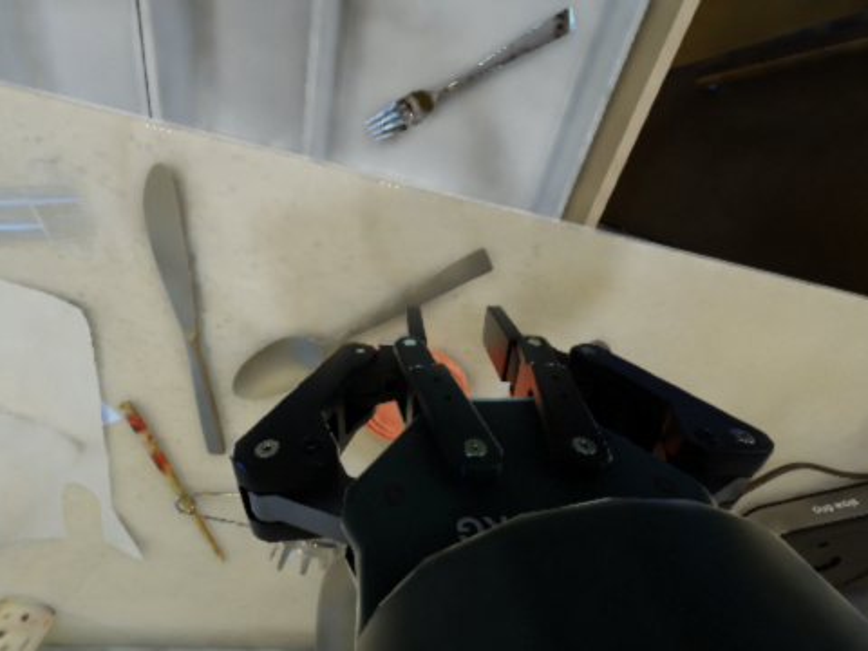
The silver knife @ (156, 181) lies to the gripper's left.
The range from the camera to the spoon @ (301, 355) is 250 mm.
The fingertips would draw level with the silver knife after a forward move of 59 mm.
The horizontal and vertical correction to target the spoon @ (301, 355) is 100 mm left and 55 mm down.
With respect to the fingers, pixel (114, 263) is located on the left.
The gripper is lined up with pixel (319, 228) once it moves 75 mm left and 37 mm up.
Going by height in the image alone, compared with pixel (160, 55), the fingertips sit lower.
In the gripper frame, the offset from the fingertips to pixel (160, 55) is 204 mm left, 148 mm up and 183 mm forward.
